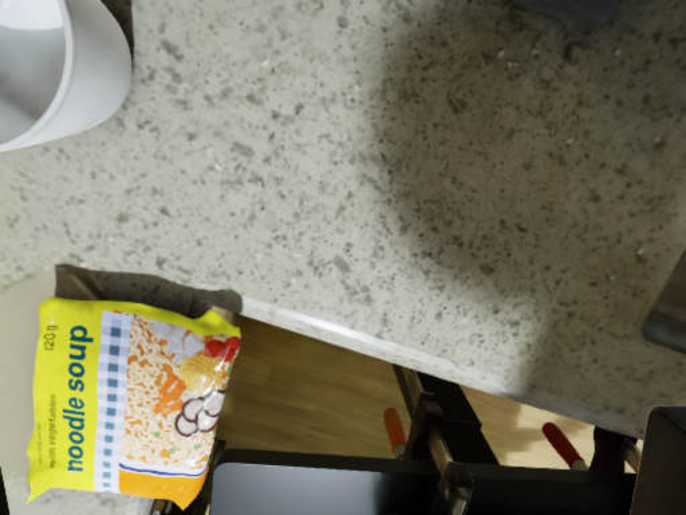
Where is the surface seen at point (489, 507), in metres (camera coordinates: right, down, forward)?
(0.137, 0.233, 0.422)

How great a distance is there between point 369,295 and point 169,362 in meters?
0.150

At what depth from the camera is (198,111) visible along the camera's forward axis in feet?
0.987

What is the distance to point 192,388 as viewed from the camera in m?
0.317

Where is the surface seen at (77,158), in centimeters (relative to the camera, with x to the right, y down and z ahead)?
(-17.9, -6.6, 30.5)

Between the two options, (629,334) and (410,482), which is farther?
(410,482)

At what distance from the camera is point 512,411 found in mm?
1412

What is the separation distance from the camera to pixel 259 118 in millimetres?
304

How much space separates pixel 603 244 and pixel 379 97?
0.666ft

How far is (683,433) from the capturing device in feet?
0.173

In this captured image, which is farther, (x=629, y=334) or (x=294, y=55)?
(x=629, y=334)

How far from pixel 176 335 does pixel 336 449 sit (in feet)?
4.043

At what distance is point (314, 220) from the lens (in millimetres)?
326

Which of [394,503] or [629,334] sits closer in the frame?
[629,334]

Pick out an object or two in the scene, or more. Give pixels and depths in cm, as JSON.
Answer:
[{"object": "noodle soup packet", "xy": [93, 394], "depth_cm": 31.4}]

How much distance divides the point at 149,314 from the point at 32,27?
189mm

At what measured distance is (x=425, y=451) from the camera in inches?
18.12

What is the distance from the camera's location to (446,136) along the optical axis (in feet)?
1.032
